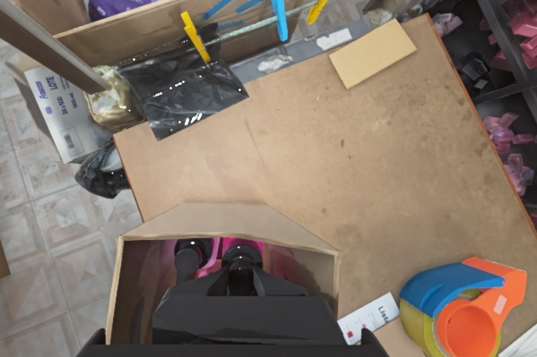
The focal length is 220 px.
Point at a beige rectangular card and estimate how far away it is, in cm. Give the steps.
Location: (350, 71)
Endpoints: (362, 36), (381, 69)
Size in the image = √((381 - 362)² + (69 - 36)²) = 38 px
Physical size ≈ 6.6 cm
Depth = focal length · physical size / size in the image = 220 · 6.6 / 38 = 38.2 cm
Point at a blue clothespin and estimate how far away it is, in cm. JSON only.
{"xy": [279, 8], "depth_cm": 33.8}
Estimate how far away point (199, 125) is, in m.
0.358
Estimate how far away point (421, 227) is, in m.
0.366
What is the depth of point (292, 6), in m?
0.415
